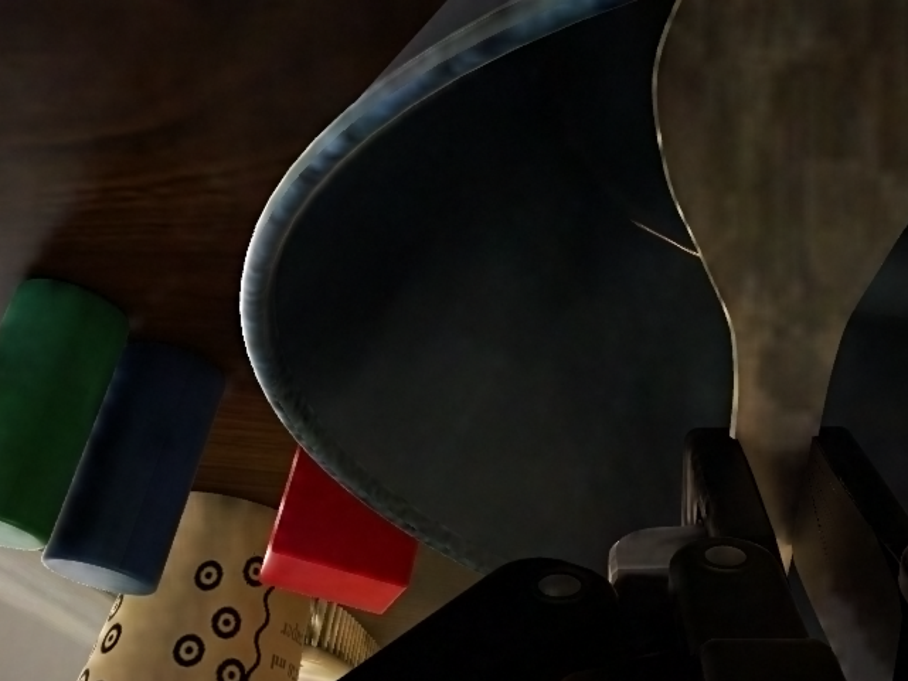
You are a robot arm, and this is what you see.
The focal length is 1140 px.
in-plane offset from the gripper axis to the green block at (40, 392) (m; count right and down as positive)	-0.147, 0.020
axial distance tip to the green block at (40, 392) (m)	0.089
